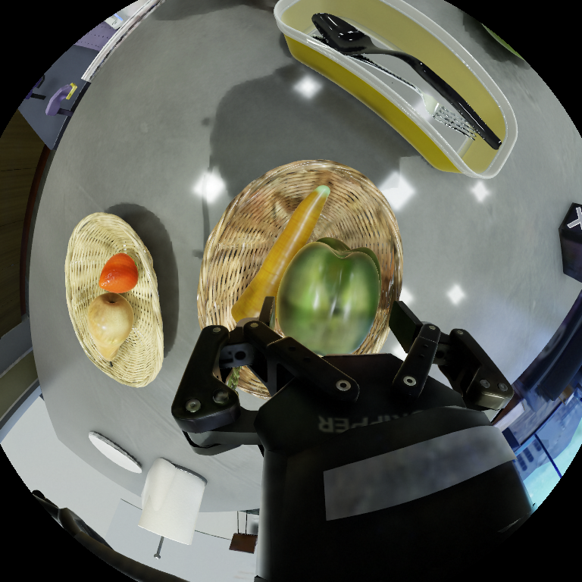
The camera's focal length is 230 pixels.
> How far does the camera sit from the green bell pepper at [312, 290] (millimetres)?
140 millimetres
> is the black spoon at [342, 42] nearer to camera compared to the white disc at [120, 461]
yes
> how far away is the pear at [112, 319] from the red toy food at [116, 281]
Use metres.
0.044 metres
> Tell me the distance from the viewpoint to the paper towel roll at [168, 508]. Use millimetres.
314 millimetres
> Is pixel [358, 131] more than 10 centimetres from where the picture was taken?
yes
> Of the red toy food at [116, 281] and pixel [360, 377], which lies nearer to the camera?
pixel [360, 377]
